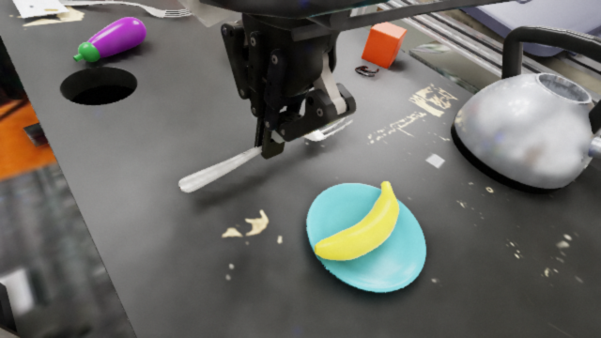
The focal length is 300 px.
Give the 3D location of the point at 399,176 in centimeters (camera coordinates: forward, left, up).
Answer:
(30.9, -10.1, -0.8)

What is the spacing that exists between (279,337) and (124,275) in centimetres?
11.1

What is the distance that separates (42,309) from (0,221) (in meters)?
0.355

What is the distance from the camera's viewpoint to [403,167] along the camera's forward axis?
31.9cm

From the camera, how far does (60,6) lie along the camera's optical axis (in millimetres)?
410

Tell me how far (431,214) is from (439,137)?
0.408 ft

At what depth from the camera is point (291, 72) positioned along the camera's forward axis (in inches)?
7.75

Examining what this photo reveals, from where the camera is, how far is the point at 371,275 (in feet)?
0.750

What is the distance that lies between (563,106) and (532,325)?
0.661 ft

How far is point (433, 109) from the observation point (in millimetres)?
406

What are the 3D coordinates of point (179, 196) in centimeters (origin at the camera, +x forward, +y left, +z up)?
(25.1, 9.9, -2.3)

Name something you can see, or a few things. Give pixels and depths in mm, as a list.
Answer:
- purple toy eggplant [100,47]: 344 mm
- kettle [528,115]: 296 mm
- fork [195,178]: 244 mm
- yellow toy banana [360,238]: 222 mm
- red block [389,43]: 434 mm

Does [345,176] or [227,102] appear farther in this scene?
[227,102]

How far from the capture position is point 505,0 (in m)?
0.158

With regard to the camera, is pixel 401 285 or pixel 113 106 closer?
pixel 401 285

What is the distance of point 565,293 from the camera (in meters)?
0.250

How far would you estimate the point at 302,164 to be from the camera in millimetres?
298

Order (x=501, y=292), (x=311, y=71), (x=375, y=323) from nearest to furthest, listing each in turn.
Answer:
1. (x=311, y=71)
2. (x=375, y=323)
3. (x=501, y=292)
